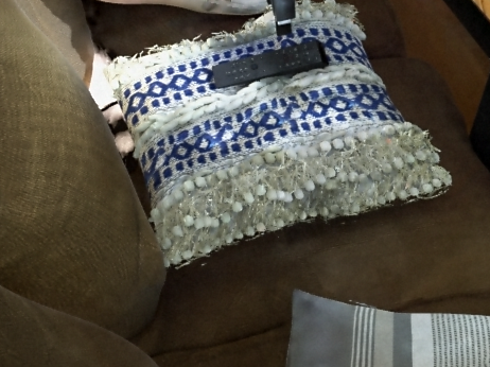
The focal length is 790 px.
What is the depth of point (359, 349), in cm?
100.0
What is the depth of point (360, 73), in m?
1.257
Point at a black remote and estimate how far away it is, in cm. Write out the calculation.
Location: (293, 64)
Opposite edges: (214, 79), (325, 51)
Apparent size = √((325 - 214)² + (79 - 51)²) = 114 px
Physical size ≈ 18.1 cm
Depth = focal length · physical size / apparent size = 790 · 18.1 / 114 = 125.4 cm
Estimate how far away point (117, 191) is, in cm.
102.7
